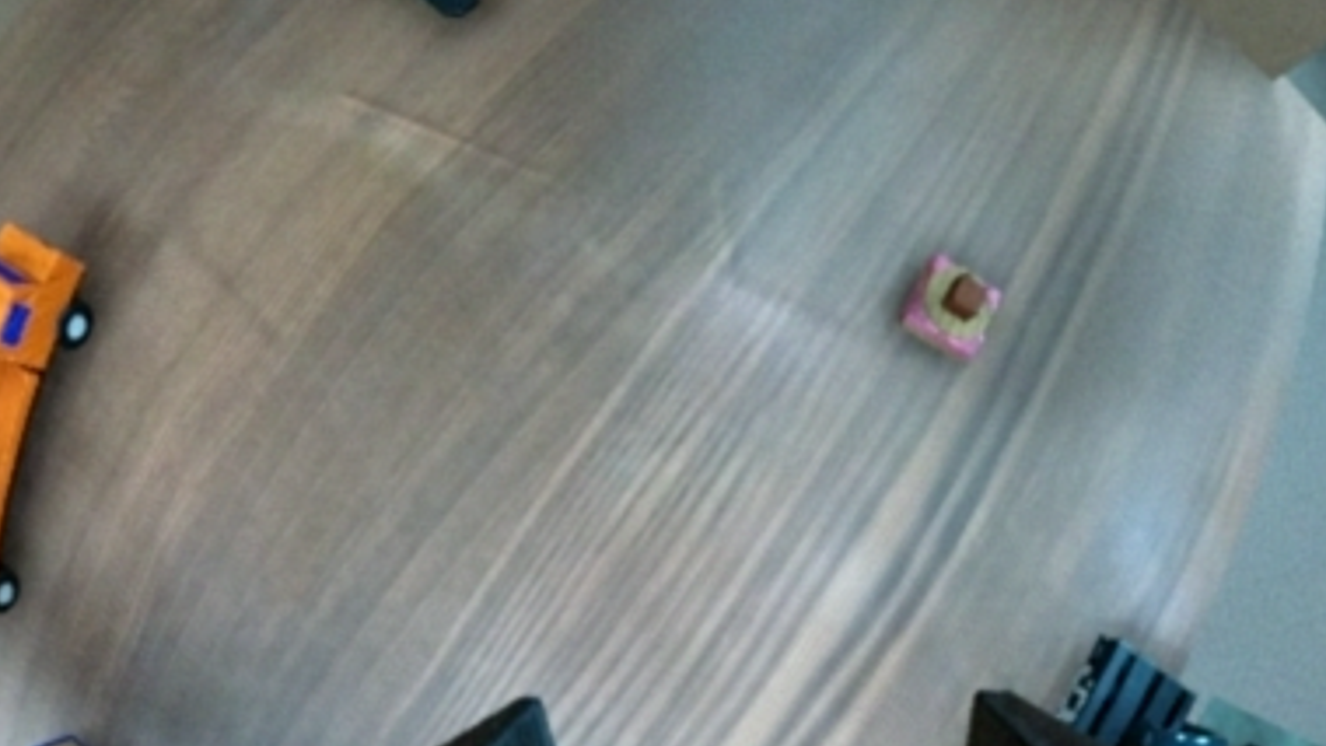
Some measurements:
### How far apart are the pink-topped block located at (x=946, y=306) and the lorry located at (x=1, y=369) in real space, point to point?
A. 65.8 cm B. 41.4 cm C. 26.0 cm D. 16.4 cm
B

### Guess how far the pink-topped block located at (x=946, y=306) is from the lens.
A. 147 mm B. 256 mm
B

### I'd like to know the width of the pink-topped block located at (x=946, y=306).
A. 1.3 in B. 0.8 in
A

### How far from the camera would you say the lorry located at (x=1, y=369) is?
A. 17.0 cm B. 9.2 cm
A

